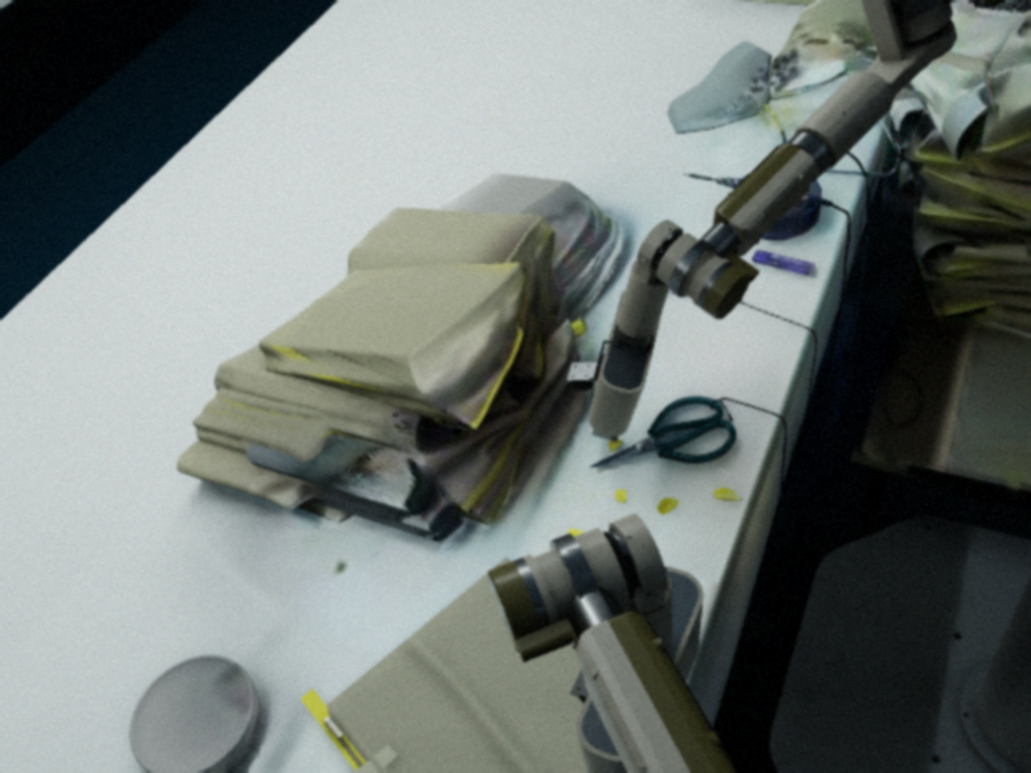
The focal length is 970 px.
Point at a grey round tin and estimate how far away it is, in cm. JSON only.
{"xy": [186, 736], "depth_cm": 97.6}
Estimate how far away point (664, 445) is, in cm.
115.4
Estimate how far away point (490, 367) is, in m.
1.10
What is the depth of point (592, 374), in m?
1.09
